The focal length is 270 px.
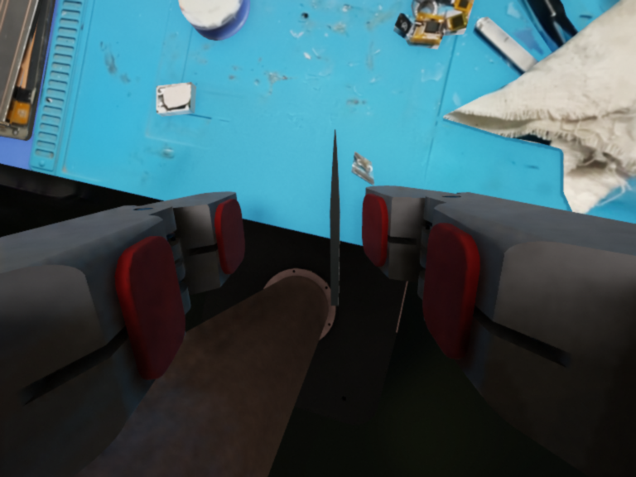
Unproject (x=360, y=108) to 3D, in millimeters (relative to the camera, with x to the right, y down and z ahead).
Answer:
(29, -87, 179)

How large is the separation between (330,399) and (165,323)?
0.706 metres

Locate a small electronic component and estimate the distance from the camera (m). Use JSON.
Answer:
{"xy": [184, 97], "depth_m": 0.192}

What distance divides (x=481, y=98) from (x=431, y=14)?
6.3 cm

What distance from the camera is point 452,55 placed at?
171 mm

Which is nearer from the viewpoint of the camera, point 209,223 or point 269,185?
point 209,223

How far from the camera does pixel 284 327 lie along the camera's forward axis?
0.344m

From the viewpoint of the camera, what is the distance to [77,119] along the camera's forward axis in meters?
0.211

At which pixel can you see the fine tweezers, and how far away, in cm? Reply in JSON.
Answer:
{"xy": [334, 175], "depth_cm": 17.9}

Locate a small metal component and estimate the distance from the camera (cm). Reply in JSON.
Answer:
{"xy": [363, 171], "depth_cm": 17.7}

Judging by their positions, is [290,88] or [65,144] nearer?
[290,88]

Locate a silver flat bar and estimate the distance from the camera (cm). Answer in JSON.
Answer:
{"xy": [523, 61], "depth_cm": 16.1}

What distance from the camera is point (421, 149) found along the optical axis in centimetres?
17.4

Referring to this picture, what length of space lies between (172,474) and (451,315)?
0.524 ft

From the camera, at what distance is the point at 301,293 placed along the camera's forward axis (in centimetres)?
50.7

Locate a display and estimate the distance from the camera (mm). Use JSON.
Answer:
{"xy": [17, 129], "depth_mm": 216}

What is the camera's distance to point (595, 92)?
0.480 feet

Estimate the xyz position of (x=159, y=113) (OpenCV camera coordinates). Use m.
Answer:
(-0.115, -0.091, 0.195)

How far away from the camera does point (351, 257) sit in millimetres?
649

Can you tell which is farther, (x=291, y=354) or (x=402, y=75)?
(x=291, y=354)

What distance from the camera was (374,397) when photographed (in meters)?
0.642

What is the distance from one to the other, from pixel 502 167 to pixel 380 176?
74 millimetres
